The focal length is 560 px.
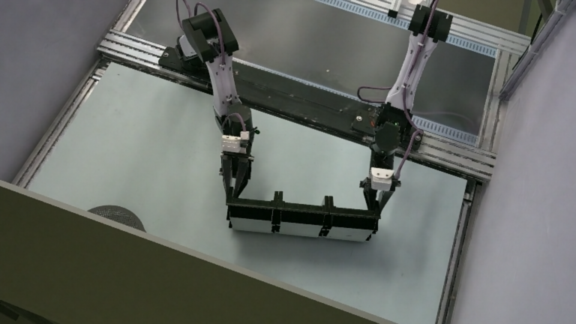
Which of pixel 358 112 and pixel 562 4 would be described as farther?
pixel 358 112

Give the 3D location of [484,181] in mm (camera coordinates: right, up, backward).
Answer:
(556, -54, -1580)

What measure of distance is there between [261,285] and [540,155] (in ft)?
3.092

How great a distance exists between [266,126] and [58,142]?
1.932ft

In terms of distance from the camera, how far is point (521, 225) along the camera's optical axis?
1154 millimetres

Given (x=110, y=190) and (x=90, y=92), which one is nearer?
(x=110, y=190)

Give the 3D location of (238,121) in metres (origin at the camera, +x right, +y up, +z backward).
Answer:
(-0.118, 0.098, -1.338)

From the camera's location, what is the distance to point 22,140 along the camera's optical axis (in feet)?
5.003

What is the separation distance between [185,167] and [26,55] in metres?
0.493

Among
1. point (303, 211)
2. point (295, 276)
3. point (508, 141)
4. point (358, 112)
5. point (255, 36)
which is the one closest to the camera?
point (303, 211)

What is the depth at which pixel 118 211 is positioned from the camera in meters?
1.397

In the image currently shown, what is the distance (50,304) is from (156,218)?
0.401 metres

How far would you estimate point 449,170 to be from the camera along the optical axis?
62.72 inches

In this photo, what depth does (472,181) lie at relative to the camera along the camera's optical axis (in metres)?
1.580

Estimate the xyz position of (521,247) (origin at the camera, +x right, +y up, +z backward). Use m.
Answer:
(0.464, -0.169, -1.107)

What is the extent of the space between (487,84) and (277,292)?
1451mm

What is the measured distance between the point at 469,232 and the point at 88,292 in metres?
1.080

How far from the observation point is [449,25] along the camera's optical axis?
4.233 feet

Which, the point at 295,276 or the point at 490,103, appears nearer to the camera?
the point at 295,276

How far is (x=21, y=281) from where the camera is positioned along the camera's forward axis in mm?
958

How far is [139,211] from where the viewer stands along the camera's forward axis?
1.470m

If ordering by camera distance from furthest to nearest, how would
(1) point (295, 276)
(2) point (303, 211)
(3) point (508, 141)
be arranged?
1. (3) point (508, 141)
2. (1) point (295, 276)
3. (2) point (303, 211)

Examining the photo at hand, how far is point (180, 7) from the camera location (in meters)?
1.808
